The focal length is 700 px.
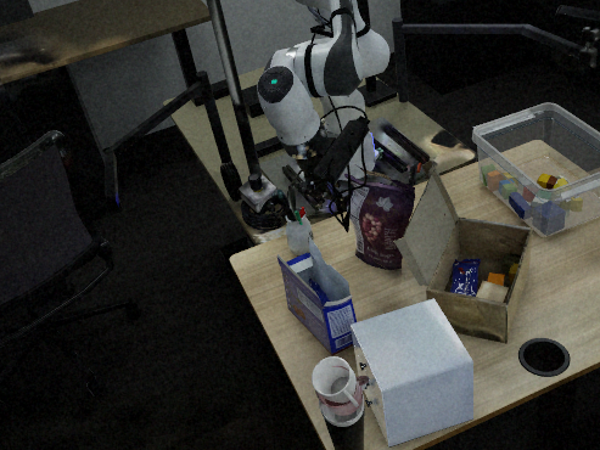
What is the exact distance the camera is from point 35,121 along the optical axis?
3.049 m

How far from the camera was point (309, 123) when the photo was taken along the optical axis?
4.214 feet

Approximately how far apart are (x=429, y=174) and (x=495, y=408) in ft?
1.573

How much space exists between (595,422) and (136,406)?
60.37 inches

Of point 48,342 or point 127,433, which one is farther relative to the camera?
point 48,342

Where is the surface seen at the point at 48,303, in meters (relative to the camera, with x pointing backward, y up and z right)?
(-2.397, -0.268, -0.861)

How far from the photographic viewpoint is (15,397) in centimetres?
263.0

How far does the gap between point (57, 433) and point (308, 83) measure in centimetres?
177.4

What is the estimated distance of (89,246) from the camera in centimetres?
237.9

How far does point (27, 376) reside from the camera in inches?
106.35

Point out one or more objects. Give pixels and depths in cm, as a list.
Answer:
- white mug (341, 380): 114.0 cm
- clear plastic bin (544, 135): 180.5 cm
- blue package box (340, 314): 137.1 cm
- white small drawer box (399, 384): 115.6 cm
- office chair (22, 256): 220.0 cm

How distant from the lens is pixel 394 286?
1.560 m

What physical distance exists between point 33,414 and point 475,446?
155.9 cm

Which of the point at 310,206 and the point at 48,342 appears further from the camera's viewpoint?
the point at 48,342

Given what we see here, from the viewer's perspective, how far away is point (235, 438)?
2.337 metres

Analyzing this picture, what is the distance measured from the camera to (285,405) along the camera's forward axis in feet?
7.899

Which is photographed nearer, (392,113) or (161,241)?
(392,113)

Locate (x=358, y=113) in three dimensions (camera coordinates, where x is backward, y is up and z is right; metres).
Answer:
(-1.846, 0.293, 0.153)
